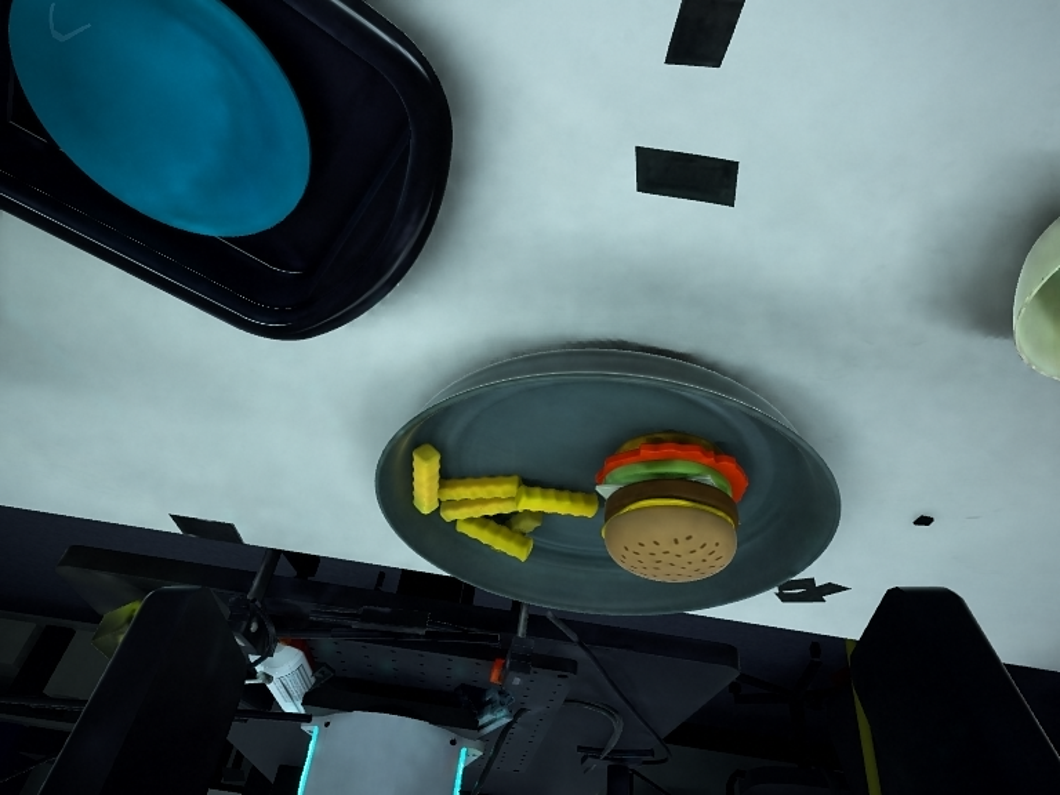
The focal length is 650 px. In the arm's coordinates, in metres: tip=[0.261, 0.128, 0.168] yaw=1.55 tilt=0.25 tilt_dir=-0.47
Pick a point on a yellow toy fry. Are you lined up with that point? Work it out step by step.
Yellow toy fry: at (562, 500)
Spot straight below the gripper: (598, 53)
Gap right in the image ~ -0.001 m
Gap up in the image ~ -0.244 m
Image right, in the arm's axes = (cos(yaw), sin(yaw)) = (cos(1.55), sin(1.55)) = (0.021, 1.000)
Image up, in the arm's axes = (-sin(yaw), cos(yaw)) = (-1.000, 0.021)
Move = gap right * image right + gap up * image up = -0.001 * (0.021, 1.000) + (-0.244) * (-1.000, 0.021) = (0.244, -0.006) m
Target = tip + move = (0.261, 0.128) + (0.244, -0.006) = (0.505, 0.122) m
Distance to move = sqrt(0.244**2 + (-0.006)**2) = 0.244 m
Lined up (within 0.02 m)? 0.244 >= 0.02, so no
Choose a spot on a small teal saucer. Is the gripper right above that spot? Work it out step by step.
Small teal saucer: at (141, 124)
Spot straight below the gripper: (598, 53)
Gap right in the image ~ -0.163 m
Gap up in the image ~ -0.029 m
Image right, in the arm's axes = (cos(yaw), sin(yaw)) = (cos(1.55), sin(1.55)) = (0.021, 1.000)
Image up, in the arm's axes = (-sin(yaw), cos(yaw)) = (-1.000, 0.021)
Move = gap right * image right + gap up * image up = -0.163 * (0.021, 1.000) + (-0.029) * (-1.000, 0.021) = (0.026, -0.164) m
Target = tip + move = (0.261, 0.128) + (0.026, -0.164) = (0.287, -0.036) m
Distance to move = sqrt(0.026**2 + (-0.164)**2) = 0.166 m
Lined up (within 0.02 m)? 0.166 >= 0.02, so no
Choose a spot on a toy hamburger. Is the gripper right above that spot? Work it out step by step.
Toy hamburger: at (654, 507)
Spot straight below the gripper: (598, 53)
Gap right in the image ~ 0.045 m
Gap up in the image ~ -0.187 m
Image right, in the arm's axes = (cos(yaw), sin(yaw)) = (cos(1.55), sin(1.55)) = (0.021, 1.000)
Image up, in the arm's axes = (-sin(yaw), cos(yaw)) = (-1.000, 0.021)
Move = gap right * image right + gap up * image up = 0.045 * (0.021, 1.000) + (-0.187) * (-1.000, 0.021) = (0.188, 0.041) m
Target = tip + move = (0.261, 0.128) + (0.188, 0.041) = (0.449, 0.169) m
Distance to move = sqrt(0.188**2 + 0.041**2) = 0.192 m
Lined up (within 0.02 m)? 0.192 >= 0.02, so no
